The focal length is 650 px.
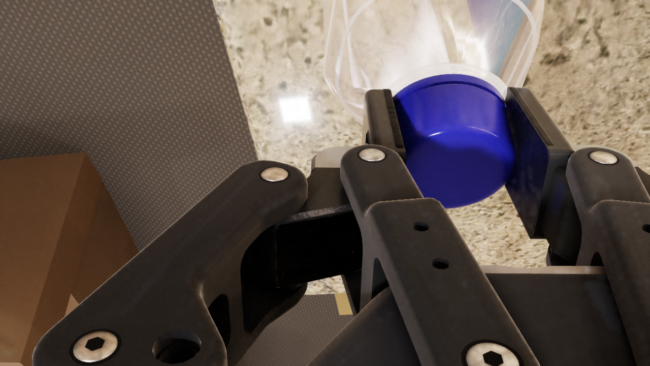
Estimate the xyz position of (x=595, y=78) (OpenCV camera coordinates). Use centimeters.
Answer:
(19.7, -7.6, 47.7)

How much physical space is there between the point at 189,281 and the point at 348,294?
0.042m

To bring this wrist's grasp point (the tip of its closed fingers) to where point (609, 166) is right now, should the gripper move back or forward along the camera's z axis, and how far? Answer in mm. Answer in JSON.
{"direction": "back", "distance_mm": 48}

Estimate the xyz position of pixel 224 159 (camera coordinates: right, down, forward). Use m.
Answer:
(-0.302, -0.071, 1.968)

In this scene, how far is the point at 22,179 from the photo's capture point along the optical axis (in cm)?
190.8

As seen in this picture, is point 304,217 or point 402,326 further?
point 304,217

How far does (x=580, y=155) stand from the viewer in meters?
0.125

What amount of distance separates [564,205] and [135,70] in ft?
5.533

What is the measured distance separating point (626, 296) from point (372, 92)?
8.6cm

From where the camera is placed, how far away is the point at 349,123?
514 mm

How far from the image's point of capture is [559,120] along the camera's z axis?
0.510 m

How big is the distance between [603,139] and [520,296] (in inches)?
18.86

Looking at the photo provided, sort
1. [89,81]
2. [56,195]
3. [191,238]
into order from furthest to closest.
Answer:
[56,195]
[89,81]
[191,238]

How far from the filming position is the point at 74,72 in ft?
5.586

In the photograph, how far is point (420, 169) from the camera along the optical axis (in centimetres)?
15.6

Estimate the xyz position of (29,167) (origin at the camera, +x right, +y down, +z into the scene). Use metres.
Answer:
(-0.873, -0.046, 1.935)

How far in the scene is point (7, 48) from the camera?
1.642 meters

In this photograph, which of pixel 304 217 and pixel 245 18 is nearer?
pixel 304 217

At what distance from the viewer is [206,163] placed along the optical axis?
1984 millimetres

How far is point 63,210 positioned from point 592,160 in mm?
1859

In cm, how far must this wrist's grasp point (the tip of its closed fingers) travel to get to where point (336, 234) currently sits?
6.1

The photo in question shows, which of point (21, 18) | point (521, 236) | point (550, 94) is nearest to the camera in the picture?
point (550, 94)

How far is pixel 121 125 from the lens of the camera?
73.03 inches

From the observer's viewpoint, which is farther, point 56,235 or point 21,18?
point 56,235

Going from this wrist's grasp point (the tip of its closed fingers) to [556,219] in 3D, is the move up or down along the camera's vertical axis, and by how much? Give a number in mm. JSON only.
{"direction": "down", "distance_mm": 23}

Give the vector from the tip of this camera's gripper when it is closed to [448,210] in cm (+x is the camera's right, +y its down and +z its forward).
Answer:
(8.3, 4.1, 43.2)
